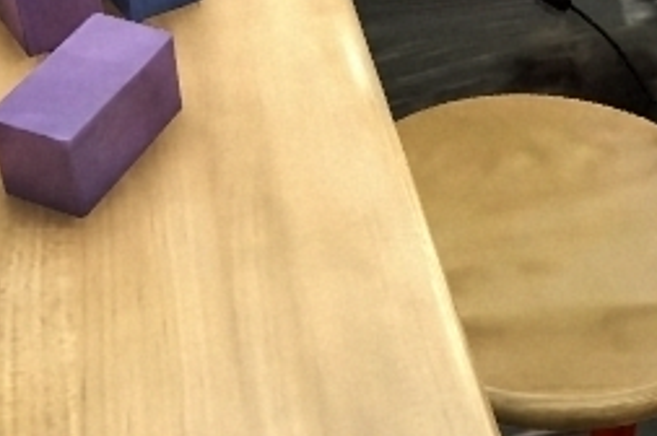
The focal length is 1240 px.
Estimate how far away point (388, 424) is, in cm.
39.6
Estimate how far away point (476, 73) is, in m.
2.24
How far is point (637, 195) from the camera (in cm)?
94.0
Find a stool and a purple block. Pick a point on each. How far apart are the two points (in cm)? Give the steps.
Stool: at (645, 263), depth ≈ 88.4 cm
Purple block: at (92, 133), depth ≈ 46.0 cm
Difference in the image plane ≈ 31.2 cm
Depth difference = 88.4 - 46.0 = 42.4 cm
Total distance = √(difference in the image plane² + depth difference²) = √(31.2² + 42.4²) = 52.6 cm
